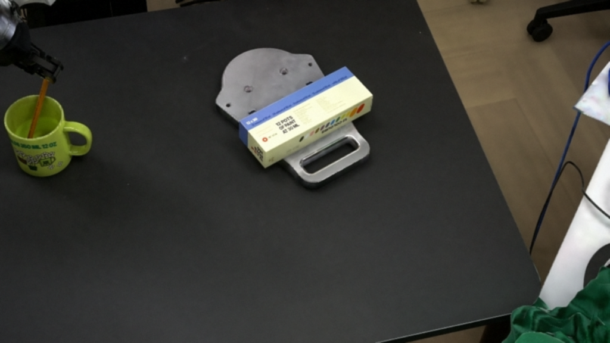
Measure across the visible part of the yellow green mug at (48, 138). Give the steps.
Real span ≈ 12.2 cm
Endpoints: (20, 98), (67, 165)
Span in the image = sqrt((67 - 20)^2 + (165 - 98)^2) = 82 px
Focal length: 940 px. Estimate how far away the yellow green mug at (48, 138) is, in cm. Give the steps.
Depth = focal length * real span / span in the image = 940 * 12.2 / 82 = 139.9 cm
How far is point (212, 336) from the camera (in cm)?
130.3
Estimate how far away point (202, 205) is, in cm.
142.4
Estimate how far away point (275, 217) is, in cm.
141.9
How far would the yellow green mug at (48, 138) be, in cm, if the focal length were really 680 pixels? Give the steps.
Depth = focal length * real span / span in the image = 680 * 12.2 / 82 = 101.2 cm
